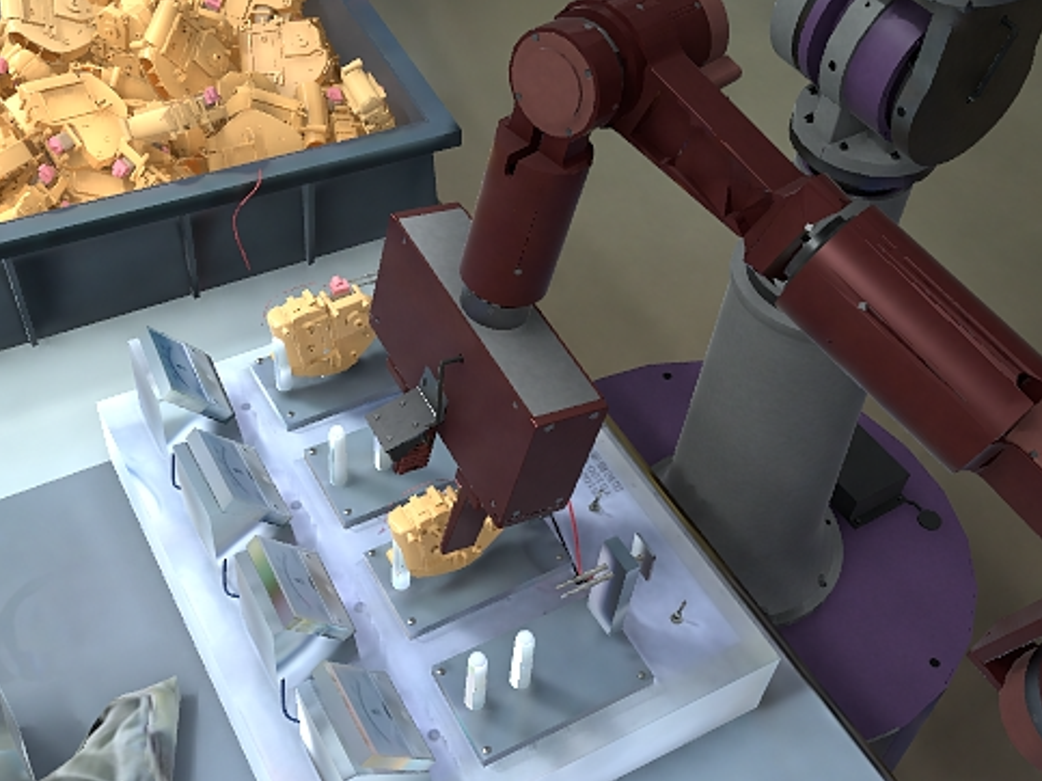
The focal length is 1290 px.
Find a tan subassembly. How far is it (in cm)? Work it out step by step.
Position in the image: (354, 80)
Endpoints: (345, 67), (386, 129)
Size in the image = sqrt((386 - 345)^2 + (129 - 67)^2) = 74 px
Physical size ≈ 6.3 cm
Distance from the camera = focal length * physical size / size in the image = 1290 * 6.3 / 74 = 109.8 cm
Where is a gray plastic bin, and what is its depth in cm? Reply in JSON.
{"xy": [42, 262], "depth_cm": 100.8}
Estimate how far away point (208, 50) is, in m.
1.106
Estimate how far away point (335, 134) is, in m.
1.130
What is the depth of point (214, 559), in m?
0.837
